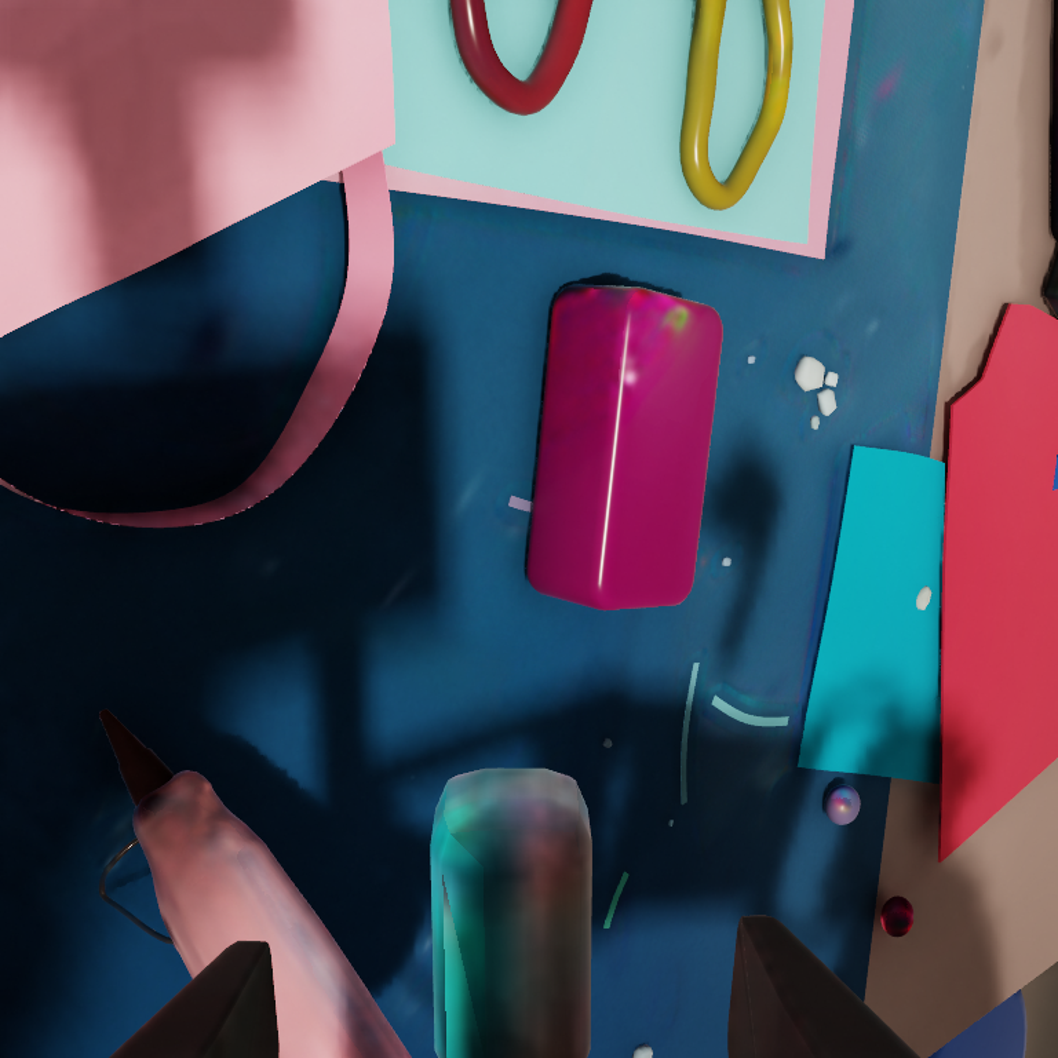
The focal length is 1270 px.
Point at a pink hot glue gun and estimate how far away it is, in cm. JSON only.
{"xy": [216, 858], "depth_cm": 24.9}
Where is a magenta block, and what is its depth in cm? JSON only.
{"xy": [655, 389], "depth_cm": 34.3}
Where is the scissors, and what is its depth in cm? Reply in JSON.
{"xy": [693, 131], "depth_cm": 36.9}
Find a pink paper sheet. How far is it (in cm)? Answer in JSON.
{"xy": [823, 128], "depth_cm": 43.0}
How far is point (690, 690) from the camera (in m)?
0.430
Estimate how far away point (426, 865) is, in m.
0.353
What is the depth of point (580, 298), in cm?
34.3
